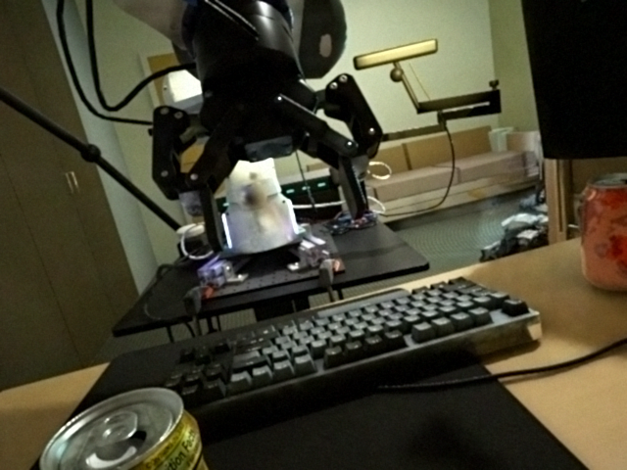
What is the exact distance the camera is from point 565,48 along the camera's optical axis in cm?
54.7

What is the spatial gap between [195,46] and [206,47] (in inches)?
0.82

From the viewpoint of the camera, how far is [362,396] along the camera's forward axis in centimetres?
33.8

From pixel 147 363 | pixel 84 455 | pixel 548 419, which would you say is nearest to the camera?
pixel 84 455

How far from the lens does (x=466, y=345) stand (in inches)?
13.92

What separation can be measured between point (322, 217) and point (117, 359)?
32.49 inches

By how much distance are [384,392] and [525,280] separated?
0.909 feet

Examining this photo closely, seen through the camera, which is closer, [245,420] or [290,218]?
[245,420]

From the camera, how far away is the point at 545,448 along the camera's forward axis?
25.1 centimetres

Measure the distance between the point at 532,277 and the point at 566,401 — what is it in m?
0.243

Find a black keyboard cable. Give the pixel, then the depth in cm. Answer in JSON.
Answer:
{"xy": [489, 377], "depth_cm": 32.3}

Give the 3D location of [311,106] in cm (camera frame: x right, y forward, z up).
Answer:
(-0.2, 27.0, 9.0)

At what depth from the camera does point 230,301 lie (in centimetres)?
72.3

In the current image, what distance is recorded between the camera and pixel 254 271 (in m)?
0.845

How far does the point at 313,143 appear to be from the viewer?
0.875ft

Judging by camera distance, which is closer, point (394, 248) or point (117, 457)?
point (117, 457)

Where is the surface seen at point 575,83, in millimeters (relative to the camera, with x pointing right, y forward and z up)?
(374, 555, 216)

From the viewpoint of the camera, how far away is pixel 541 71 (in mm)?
596
